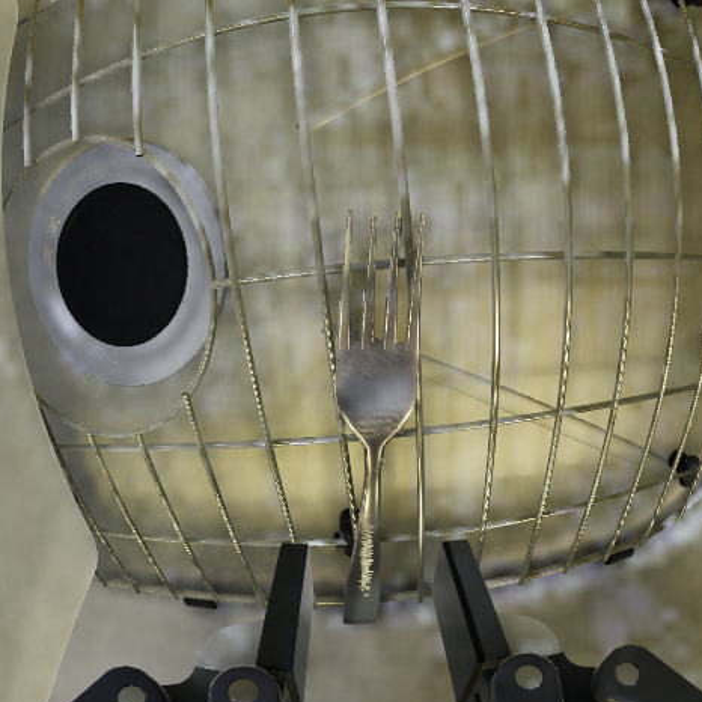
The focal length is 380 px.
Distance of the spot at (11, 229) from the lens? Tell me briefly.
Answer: The depth of the spot at (11, 229) is 13.2 cm.
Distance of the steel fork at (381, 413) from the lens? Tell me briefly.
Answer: The depth of the steel fork at (381, 413) is 11.7 cm.
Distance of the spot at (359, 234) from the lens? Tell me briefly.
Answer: The depth of the spot at (359, 234) is 13.6 cm.
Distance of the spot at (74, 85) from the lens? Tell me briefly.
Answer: The depth of the spot at (74, 85) is 8.6 cm.
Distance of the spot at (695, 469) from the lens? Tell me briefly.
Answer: The depth of the spot at (695, 469) is 14.0 cm.
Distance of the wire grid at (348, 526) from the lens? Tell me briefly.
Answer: The depth of the wire grid at (348, 526) is 15.1 cm.
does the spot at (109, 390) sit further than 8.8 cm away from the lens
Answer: yes
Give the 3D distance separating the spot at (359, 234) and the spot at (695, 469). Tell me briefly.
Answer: Measured point to point, the spot at (359, 234) and the spot at (695, 469) are 21.3 cm apart.
